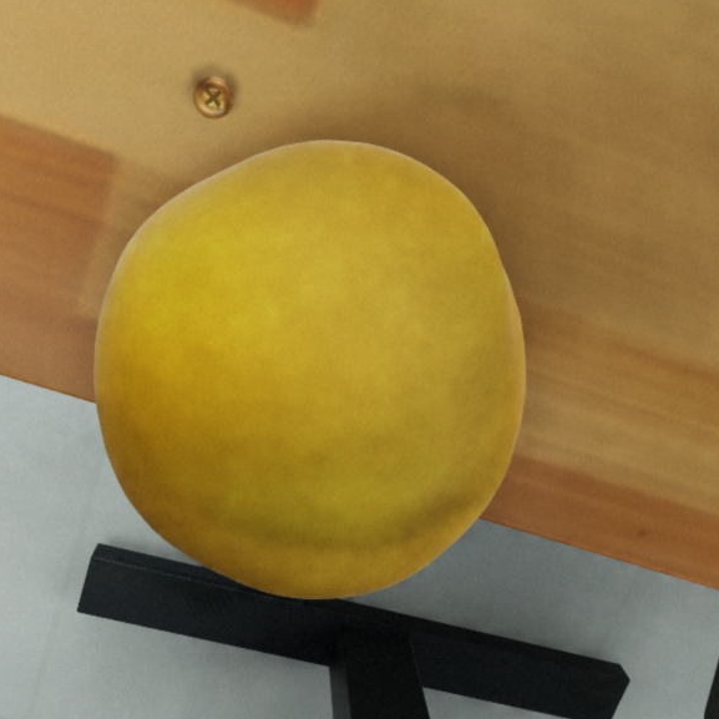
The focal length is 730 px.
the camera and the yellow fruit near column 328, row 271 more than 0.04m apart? Yep.
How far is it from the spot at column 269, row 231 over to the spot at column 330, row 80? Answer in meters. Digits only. 0.058
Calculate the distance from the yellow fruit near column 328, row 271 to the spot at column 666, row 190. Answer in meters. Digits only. 0.089
